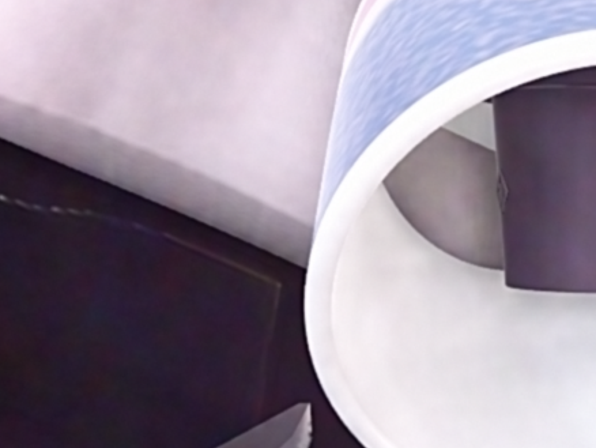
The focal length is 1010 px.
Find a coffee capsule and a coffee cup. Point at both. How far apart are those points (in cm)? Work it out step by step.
Coffee capsule: pixel (546, 157), depth ≈ 17.2 cm
Coffee cup: pixel (554, 387), depth ≈ 18.5 cm
Difference in the image plane ≈ 4.0 cm
Depth difference = 18.5 - 17.2 = 1.3 cm
Distance = sqrt(difference in the image plane^2 + depth difference^2) = sqrt(4.0^2 + 1.3^2) = 4.2 cm
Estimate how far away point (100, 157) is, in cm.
19.6
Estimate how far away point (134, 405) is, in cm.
19.7
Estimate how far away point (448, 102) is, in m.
0.119
